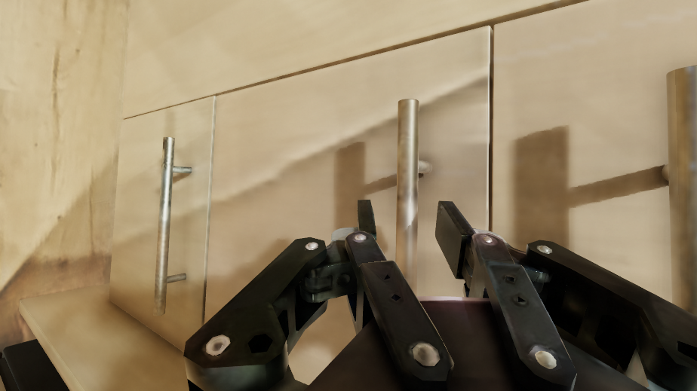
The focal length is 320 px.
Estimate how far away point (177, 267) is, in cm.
39.5
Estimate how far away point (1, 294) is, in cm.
50.4
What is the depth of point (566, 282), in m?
0.116
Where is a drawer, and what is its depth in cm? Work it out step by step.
Position in the image: (179, 207)
Opposite edges: (155, 332), (167, 107)
Size in pixels = √((167 − 155)² + (332 − 107)²) = 225 px
Real size ≈ 30.2 cm
Depth = focal length × real size / size in pixels = 320 × 30.2 / 225 = 43.0 cm
